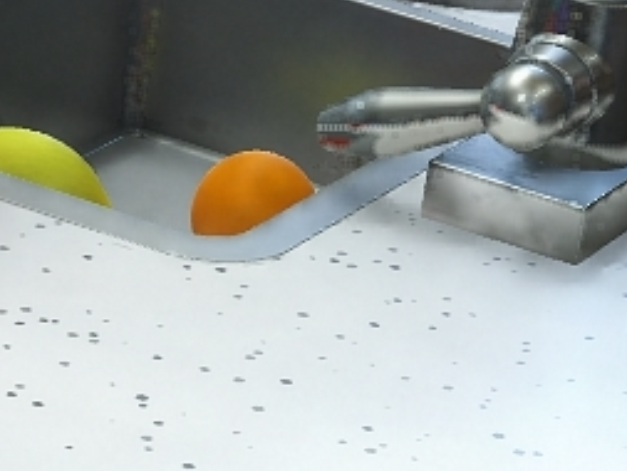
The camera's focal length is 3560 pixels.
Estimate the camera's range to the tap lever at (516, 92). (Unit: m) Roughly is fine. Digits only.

1.0

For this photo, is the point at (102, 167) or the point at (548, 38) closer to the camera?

point at (548, 38)

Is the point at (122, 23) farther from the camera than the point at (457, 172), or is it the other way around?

point at (122, 23)

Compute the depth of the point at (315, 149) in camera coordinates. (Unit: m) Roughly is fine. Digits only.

1.2

